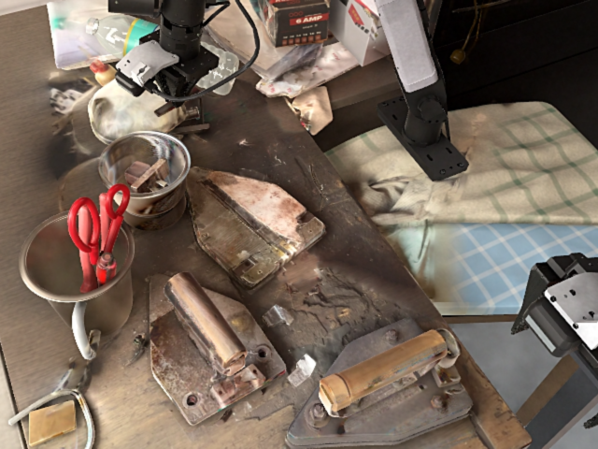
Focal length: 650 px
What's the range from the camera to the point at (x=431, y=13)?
1.24 metres
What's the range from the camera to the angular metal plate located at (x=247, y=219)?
1.02 metres
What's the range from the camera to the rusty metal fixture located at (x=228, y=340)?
0.80 metres
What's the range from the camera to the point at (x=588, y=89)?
1.53 metres
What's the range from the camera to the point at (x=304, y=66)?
1.25 metres
